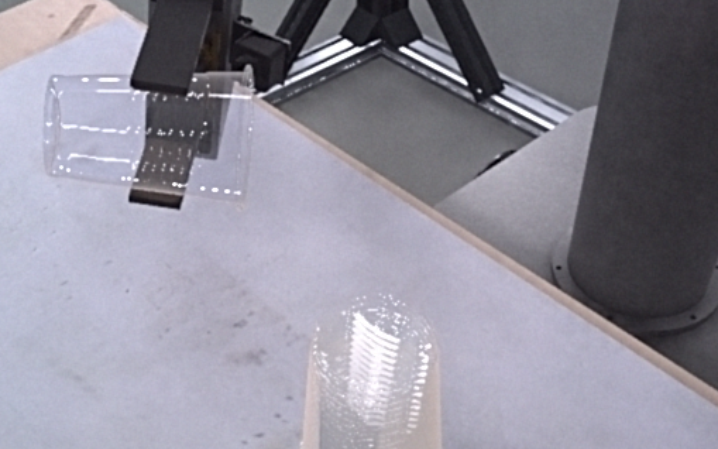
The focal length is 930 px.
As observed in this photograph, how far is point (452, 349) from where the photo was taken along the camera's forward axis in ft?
1.886

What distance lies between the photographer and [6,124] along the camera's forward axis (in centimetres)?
75.4

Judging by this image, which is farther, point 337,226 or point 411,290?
point 337,226

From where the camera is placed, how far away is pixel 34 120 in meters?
0.757

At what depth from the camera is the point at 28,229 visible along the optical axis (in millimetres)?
660

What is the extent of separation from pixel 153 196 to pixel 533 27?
171.0 cm

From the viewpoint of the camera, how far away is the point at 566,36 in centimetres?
201.9

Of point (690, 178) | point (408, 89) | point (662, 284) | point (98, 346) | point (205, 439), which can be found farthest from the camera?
point (408, 89)

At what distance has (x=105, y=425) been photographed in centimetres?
53.5

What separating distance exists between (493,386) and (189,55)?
10.44 inches

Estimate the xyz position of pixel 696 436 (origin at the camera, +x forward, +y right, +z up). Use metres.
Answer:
(0.527, 0.188, -0.119)

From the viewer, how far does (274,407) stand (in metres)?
0.544

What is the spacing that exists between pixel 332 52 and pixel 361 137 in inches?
9.29

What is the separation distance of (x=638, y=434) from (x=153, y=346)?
294 millimetres

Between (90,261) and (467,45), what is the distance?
4.102 feet

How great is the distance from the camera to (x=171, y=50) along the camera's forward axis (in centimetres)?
43.1

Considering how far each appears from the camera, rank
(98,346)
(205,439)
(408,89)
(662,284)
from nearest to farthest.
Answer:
(205,439), (98,346), (662,284), (408,89)

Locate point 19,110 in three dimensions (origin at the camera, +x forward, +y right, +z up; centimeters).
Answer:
(76.8, -28.4, 9.5)

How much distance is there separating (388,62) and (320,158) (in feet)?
4.202

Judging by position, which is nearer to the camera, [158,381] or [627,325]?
[158,381]

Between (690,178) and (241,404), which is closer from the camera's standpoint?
(241,404)

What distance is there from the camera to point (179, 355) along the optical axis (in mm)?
574

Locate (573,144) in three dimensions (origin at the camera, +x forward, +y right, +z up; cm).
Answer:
(127.7, 28.8, 10.7)
